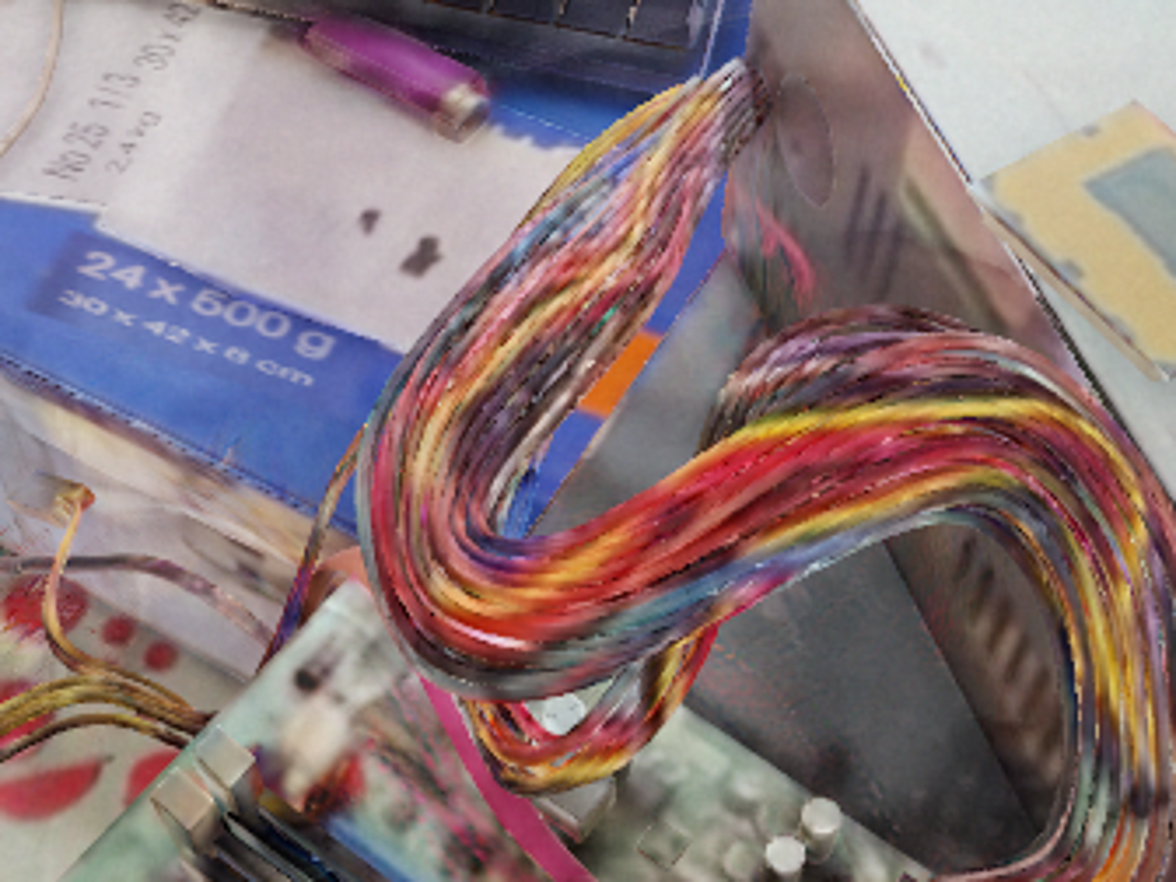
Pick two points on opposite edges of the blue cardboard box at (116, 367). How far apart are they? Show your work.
Actual size: about 7.3 cm
Edge pixels: (72, 454), (170, 263)
Size in pixels = sqrt((170 - 72)^2 + (454 - 263)^2) = 215 px
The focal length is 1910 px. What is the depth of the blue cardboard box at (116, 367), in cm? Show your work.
Distance from the camera = focal length * actual size / size in pixels = 1910 * 7.3 / 215 = 64.9 cm
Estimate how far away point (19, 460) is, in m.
0.694
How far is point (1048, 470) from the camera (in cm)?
20.7
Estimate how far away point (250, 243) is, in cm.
62.3
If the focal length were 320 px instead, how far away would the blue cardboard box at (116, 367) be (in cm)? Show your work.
Distance from the camera = focal length * actual size / size in pixels = 320 * 7.3 / 215 = 10.9 cm
